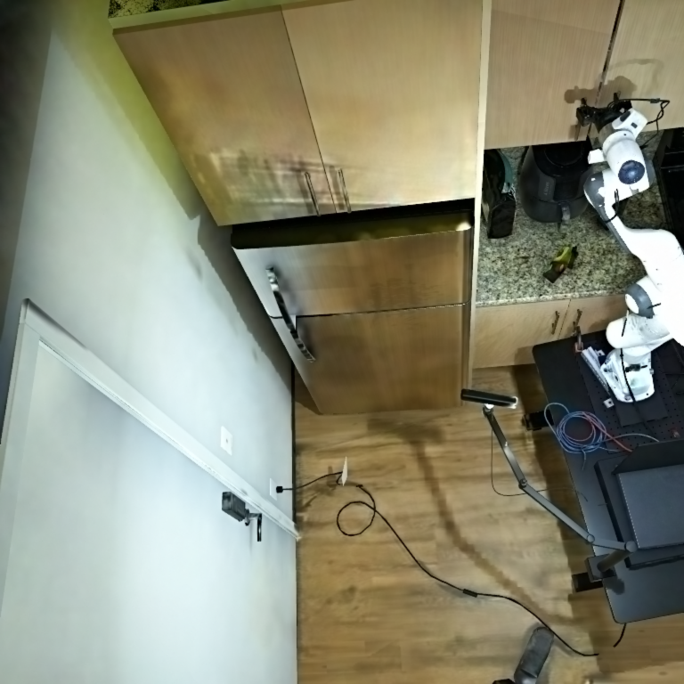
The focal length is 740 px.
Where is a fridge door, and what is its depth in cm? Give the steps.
Position in the image: (338, 378)
Endpoints: (295, 365), (469, 352)
Apparent span = sqrt((469 - 295)^2 + (365 - 352)^2) = 174 px
True span ≈ 73.9 cm
Distance from the camera = focal length * true span / apparent span = 740 * 73.9 / 174 = 314.3 cm
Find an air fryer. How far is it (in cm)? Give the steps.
Position in the image: (537, 207)
Endpoints: (527, 214), (580, 214)
Apparent span = 580 - 527 = 53 px
True span ≈ 21.5 cm
Distance from the camera = focal length * true span / apparent span = 740 * 21.5 / 53 = 300.2 cm
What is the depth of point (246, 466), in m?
2.853
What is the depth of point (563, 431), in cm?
284.1
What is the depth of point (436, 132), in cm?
192.2
